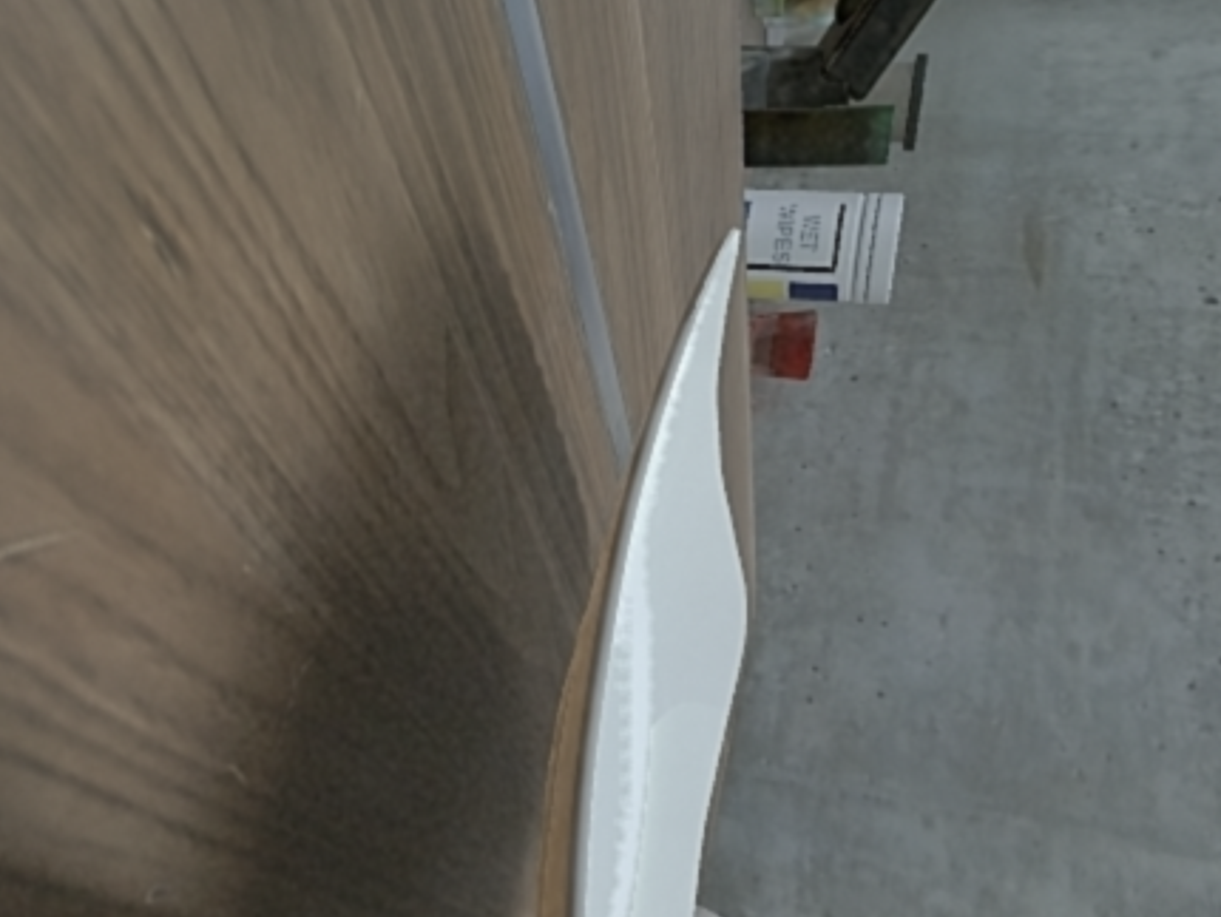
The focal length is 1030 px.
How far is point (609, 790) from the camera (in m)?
0.229
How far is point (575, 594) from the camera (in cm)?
37.6
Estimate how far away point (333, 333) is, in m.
0.188
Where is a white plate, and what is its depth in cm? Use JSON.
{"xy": [606, 892], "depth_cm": 23.6}
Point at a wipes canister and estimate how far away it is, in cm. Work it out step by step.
Position in the image: (822, 228)
Endpoints: (820, 300), (823, 193)
Size in pixels = sqrt((823 - 820)^2 + (300 - 193)^2) = 107 px
Actual size: about 10.1 cm
Depth = focal length * actual size / size in pixels = 1030 * 10.1 / 107 = 97.2 cm
